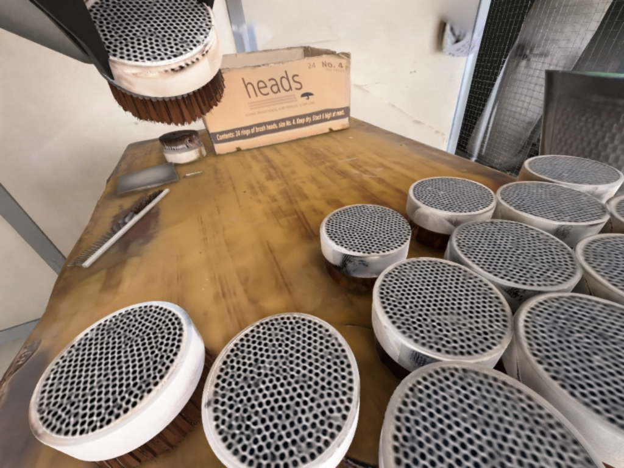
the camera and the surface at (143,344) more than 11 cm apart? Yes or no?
yes
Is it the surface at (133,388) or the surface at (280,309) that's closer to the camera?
the surface at (133,388)
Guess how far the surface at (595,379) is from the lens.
about 12.5 cm
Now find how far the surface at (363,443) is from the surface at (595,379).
about 12.2 cm
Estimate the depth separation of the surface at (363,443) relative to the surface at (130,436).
about 2.2 cm
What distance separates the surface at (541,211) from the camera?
about 23.6 cm
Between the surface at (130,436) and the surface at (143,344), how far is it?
about 4.7 cm
